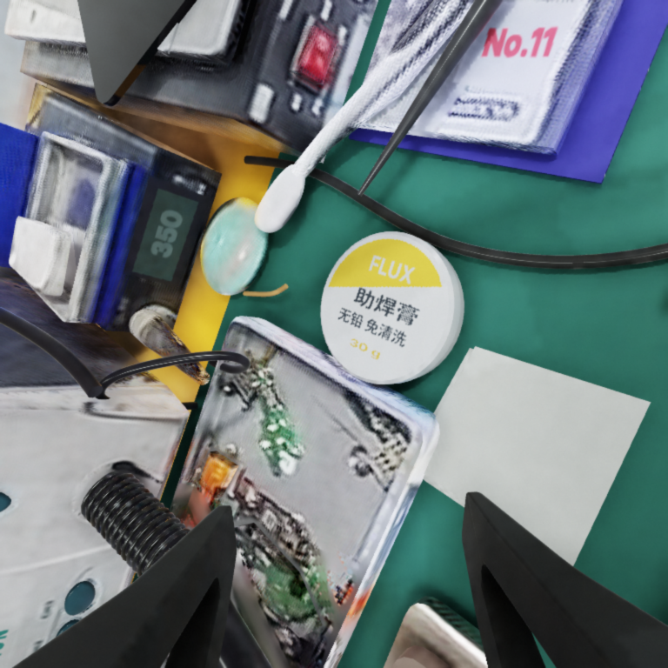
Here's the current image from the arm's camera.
Can you see whether the white cloth at (500,450) or pixel (203,196) is farther from the camera? Answer: pixel (203,196)
Is it the pale turquoise disc at (247,250) or the purple mat at (613,88) that's farther from the camera? Answer: the pale turquoise disc
i need the depth for pixel (329,250)
(in inches) Answer: 7.0 inches
